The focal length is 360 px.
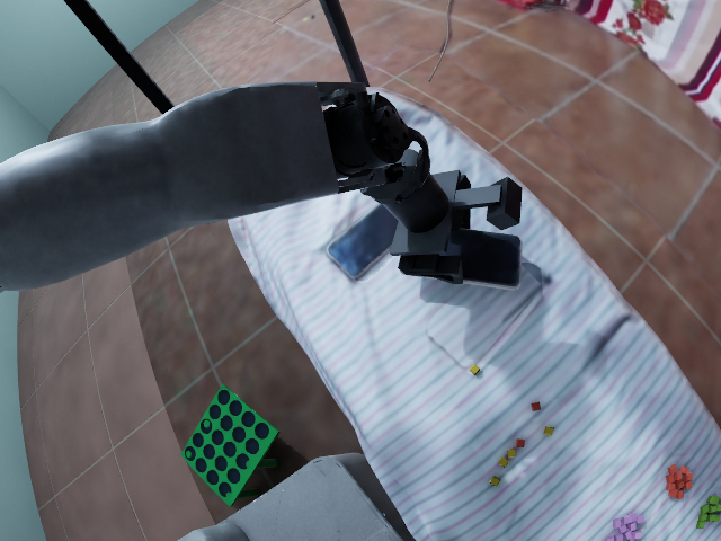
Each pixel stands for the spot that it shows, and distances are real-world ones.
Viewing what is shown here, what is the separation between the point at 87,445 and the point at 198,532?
1.029 metres

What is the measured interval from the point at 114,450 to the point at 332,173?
1410 mm

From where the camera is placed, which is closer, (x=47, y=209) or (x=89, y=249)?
(x=47, y=209)

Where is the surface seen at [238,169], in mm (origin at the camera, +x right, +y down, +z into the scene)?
(-80, -66, 221)

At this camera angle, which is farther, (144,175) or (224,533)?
(224,533)

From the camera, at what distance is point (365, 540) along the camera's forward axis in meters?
0.532

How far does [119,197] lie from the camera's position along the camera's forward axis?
19.1 cm

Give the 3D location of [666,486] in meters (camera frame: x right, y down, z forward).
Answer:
(0.373, 0.263, 0.273)

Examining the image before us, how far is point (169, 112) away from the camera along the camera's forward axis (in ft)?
0.666

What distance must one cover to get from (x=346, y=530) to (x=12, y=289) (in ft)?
2.085

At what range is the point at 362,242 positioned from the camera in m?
0.532

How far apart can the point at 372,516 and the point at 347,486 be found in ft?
0.244

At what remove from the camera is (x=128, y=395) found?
43.88 inches

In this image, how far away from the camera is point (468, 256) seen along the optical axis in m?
0.442

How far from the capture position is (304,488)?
0.603m

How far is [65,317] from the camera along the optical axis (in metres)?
1.442

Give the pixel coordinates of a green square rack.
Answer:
[228,462]

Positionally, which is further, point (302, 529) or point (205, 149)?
point (302, 529)
